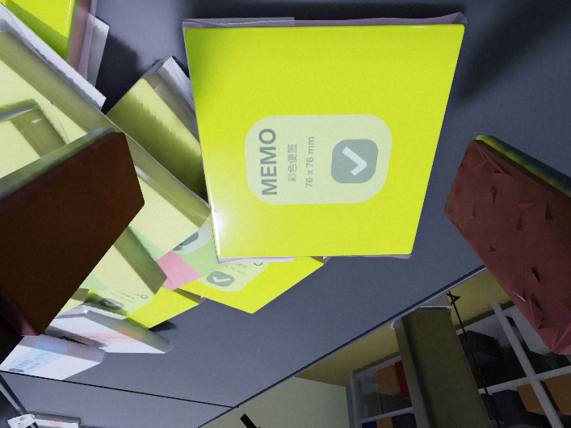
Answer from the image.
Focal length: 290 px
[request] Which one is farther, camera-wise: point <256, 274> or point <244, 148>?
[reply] point <256, 274>
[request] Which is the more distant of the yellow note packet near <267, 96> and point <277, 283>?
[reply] point <277, 283>
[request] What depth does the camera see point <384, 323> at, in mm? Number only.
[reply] 239
